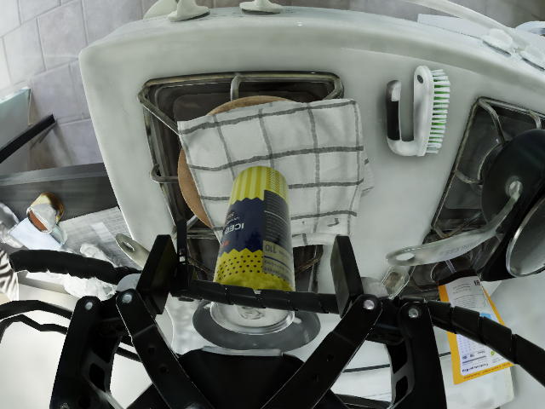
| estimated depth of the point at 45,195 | 53.8cm |
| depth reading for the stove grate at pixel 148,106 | 24.7cm |
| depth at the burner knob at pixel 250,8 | 25.3cm |
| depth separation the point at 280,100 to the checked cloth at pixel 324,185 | 3.8cm |
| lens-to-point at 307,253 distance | 44.6cm |
